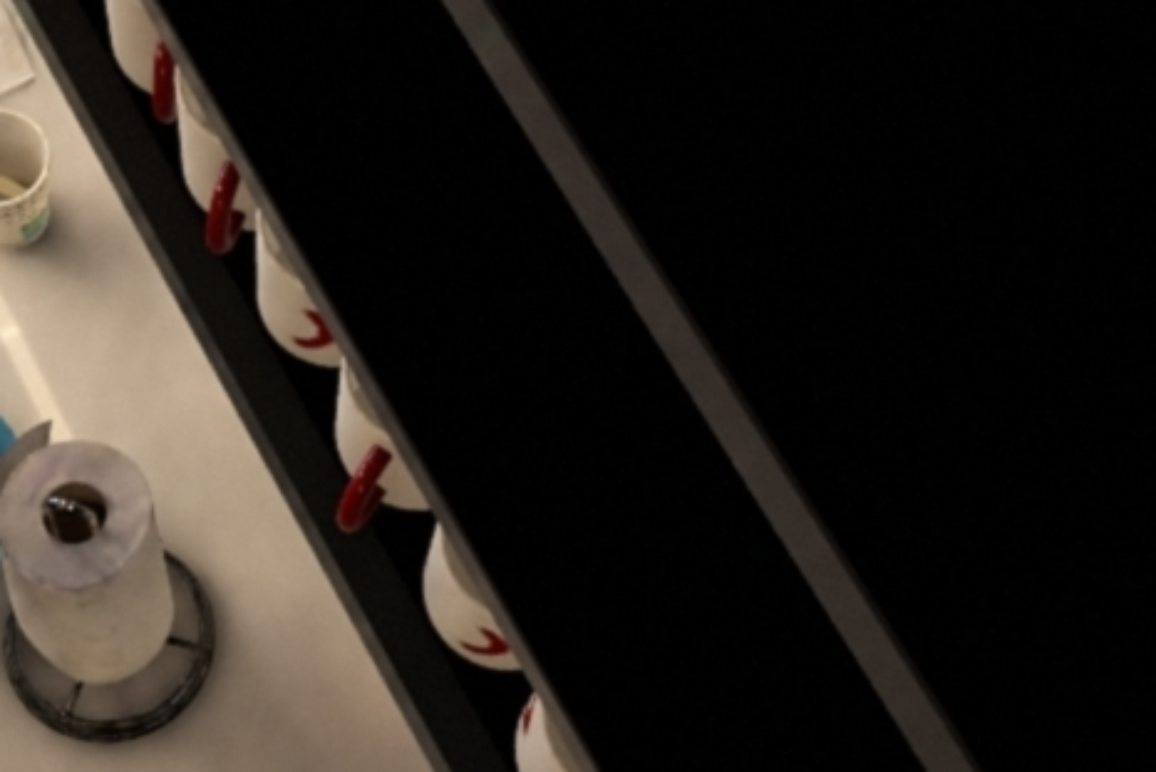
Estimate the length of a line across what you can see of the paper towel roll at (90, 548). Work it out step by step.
Real size ≈ 10.4 cm
Endpoints: (5, 570), (158, 531)
Apparent size = √((158 - 5)² + (570 - 531)²) = 158 px
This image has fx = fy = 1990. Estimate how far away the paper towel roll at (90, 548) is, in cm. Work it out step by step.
Distance = focal length × real size / apparent size = 1990 × 10.4 / 158 = 131.0 cm
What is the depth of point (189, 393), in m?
1.70
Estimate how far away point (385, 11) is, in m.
0.78
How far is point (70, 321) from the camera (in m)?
1.71
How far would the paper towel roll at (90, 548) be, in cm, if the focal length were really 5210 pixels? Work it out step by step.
Distance = focal length × real size / apparent size = 5210 × 10.4 / 158 = 342.9 cm
